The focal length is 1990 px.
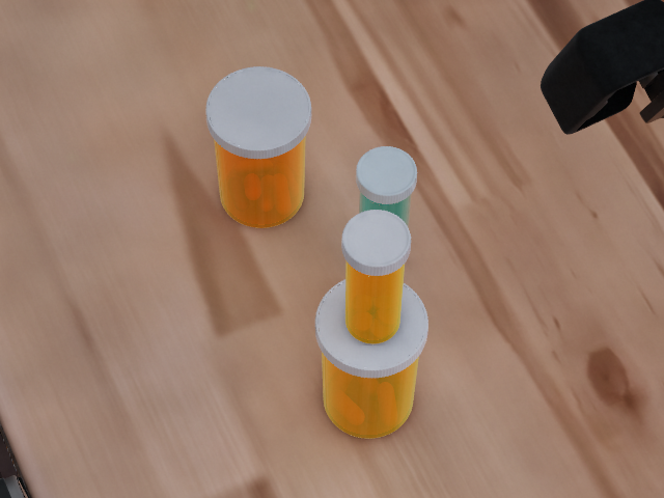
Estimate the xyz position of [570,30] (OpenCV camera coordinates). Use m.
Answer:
(0.116, -0.107, 0.973)

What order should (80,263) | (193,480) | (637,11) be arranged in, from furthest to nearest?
(80,263)
(193,480)
(637,11)

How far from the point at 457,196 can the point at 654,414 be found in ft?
0.457

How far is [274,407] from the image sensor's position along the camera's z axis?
860 mm

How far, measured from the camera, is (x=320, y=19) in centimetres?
97.6

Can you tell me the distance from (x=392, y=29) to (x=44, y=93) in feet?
0.564

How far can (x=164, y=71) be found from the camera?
3.144 feet

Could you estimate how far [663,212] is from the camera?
0.916 m

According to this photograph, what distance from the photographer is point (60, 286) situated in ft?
2.926

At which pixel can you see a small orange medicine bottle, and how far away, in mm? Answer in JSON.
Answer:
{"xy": [378, 295], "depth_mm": 766}

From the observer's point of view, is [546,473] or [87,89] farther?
[87,89]

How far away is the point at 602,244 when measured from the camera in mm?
906

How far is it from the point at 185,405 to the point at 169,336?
0.035m

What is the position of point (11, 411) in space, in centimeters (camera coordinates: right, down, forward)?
(-13.8, 7.0, 85.8)

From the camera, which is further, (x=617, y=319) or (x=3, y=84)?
(x=3, y=84)

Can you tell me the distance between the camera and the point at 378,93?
95.2 centimetres

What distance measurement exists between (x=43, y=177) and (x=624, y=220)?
0.882 ft

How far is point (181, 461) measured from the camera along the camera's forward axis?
0.845 m
